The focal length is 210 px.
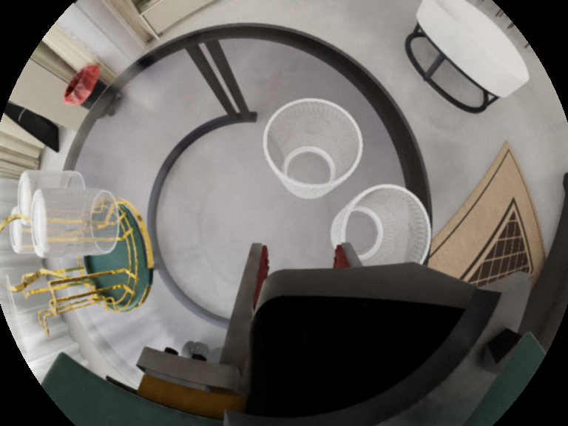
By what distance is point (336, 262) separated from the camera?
0.100 metres

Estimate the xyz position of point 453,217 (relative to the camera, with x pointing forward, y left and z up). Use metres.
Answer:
(0.628, -0.682, -0.016)

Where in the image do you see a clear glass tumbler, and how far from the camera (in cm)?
[318, 129], 19.8 cm

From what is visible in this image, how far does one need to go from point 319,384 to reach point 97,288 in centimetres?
44.0

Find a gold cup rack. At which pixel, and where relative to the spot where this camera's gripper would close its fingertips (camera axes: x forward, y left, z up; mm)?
(149, 255), offset (143, 202, -38)

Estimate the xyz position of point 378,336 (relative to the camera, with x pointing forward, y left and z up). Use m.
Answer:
(0.026, -0.015, -0.020)

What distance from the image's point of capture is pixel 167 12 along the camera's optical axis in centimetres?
69.5

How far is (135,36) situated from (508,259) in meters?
2.453

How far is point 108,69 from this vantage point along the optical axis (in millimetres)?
660

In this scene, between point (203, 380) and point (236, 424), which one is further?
point (203, 380)

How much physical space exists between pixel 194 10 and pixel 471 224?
2.032m

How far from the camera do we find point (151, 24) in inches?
27.62

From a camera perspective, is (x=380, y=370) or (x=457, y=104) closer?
(x=380, y=370)

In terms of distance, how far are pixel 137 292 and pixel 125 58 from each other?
4.383ft

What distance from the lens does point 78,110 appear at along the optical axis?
2.269 feet

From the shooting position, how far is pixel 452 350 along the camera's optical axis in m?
0.010

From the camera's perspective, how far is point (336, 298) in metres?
0.026

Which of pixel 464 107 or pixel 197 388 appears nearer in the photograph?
pixel 197 388

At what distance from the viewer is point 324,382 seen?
27mm
